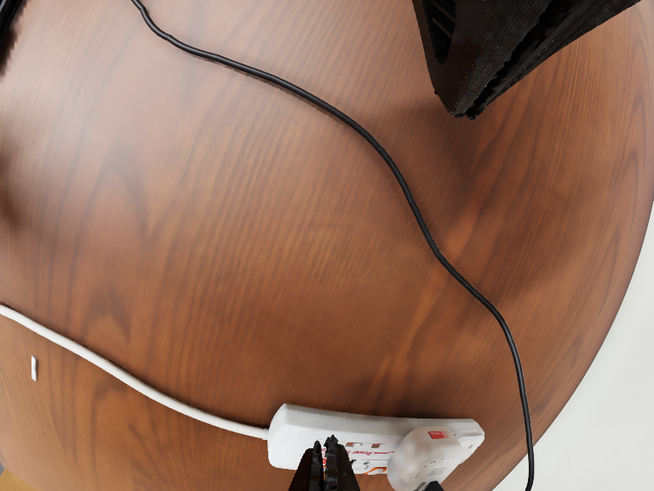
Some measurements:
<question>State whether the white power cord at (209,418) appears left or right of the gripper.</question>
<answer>Hmm, left.</answer>
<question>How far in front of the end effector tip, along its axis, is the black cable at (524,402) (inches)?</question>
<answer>It's 1.3 in.</answer>
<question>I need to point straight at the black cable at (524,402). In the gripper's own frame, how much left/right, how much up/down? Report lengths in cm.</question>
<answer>To center the black cable at (524,402) on the tool axis, the gripper moves 12.1 cm to the right and 2.5 cm down.</answer>
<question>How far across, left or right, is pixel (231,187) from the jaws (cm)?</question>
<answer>Maybe 5.3 cm to the left.</answer>
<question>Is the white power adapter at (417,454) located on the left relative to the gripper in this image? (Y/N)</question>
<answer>N</answer>
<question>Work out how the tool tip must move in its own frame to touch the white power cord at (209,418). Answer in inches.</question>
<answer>In the gripper frame, the offset from the fingertips to the white power cord at (209,418) is 3.5 in to the left, 3.0 in down and 2.9 in forward.</answer>
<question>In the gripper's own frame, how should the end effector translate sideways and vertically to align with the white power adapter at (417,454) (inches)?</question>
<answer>Move the gripper 2.6 in to the right and 3.6 in down.</answer>
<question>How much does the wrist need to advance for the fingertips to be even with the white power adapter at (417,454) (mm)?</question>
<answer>Still 53 mm.</answer>
